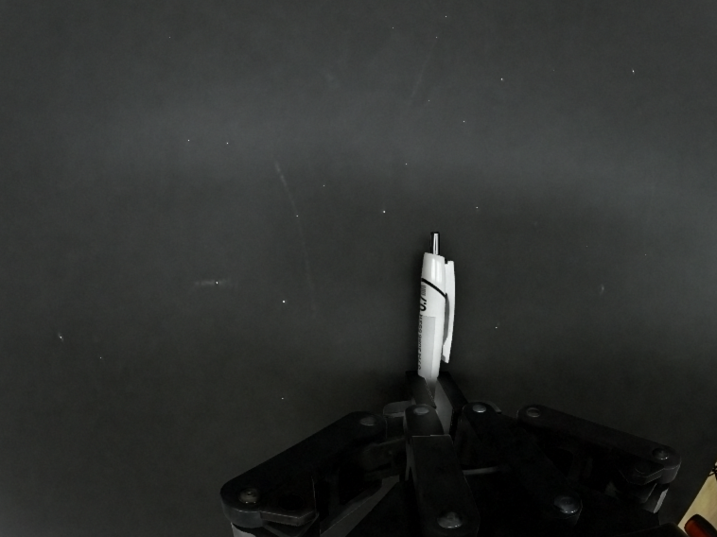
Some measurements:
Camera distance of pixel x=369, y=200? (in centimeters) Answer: 15.4
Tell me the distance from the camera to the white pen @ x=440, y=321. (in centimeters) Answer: 15.1
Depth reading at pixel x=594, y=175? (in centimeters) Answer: 15.5
